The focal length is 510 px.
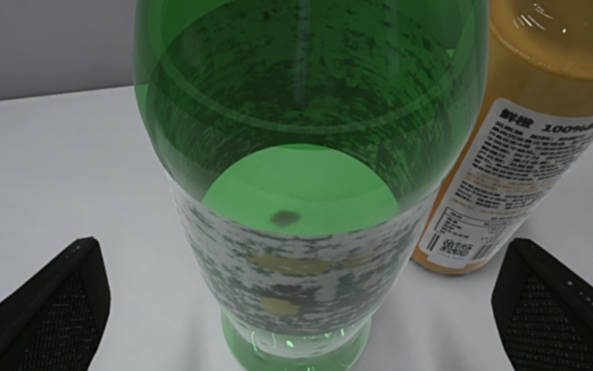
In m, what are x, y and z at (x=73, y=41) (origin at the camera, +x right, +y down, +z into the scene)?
(-0.123, -0.080, 0.279)

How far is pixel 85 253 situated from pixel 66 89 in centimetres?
22.5

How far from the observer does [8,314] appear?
0.314 feet

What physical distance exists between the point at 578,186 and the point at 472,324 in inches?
4.04

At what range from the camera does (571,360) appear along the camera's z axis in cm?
10.1

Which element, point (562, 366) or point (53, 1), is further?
point (53, 1)

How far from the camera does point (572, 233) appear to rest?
261mm

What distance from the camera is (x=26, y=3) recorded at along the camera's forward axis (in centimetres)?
25.4

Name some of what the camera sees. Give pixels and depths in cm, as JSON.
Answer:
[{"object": "green soda bottle", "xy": [364, 103], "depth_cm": 6.3}]

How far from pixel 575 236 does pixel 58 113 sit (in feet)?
0.96

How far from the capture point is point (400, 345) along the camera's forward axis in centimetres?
23.1

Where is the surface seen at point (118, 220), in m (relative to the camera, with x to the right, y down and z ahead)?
(-0.092, 0.018, 0.261)

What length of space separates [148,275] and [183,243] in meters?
0.02

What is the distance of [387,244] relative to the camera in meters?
0.10

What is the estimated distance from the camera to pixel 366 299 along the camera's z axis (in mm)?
118

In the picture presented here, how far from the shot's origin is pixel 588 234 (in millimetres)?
261

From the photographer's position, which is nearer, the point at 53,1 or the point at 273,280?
the point at 273,280

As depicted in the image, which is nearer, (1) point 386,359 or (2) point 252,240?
(2) point 252,240
